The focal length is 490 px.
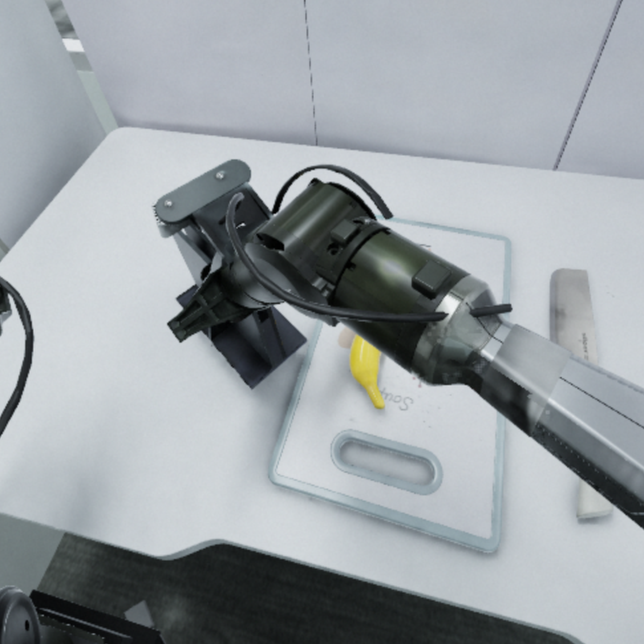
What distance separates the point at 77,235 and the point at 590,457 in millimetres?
728

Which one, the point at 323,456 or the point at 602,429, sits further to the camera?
the point at 323,456

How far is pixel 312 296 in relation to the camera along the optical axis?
253 mm

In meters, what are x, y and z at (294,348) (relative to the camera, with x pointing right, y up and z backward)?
(-0.030, -0.019, -0.558)

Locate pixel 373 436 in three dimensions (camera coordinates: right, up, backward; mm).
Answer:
(54, -104, -548)

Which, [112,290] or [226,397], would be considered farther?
[112,290]

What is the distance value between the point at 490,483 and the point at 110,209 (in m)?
0.635

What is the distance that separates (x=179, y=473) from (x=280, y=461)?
0.106 m

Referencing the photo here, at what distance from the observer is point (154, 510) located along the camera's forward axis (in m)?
0.544

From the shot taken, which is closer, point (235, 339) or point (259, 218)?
point (259, 218)

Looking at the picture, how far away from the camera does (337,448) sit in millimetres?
545

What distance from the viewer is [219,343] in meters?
0.571

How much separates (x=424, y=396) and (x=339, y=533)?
15.3cm

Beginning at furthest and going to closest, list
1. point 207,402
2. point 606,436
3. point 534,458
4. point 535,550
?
point 207,402
point 534,458
point 535,550
point 606,436

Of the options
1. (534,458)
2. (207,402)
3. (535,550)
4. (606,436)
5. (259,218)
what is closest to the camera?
(606,436)

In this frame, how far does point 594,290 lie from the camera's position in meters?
0.620

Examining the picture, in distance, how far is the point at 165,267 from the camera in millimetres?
686

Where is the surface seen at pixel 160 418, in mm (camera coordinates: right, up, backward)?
(-178, -93, -586)

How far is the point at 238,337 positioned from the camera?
1.876 ft

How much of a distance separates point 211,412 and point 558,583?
362 millimetres

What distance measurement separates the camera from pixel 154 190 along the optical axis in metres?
0.763

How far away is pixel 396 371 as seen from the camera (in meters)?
0.580

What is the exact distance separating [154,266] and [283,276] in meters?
0.487
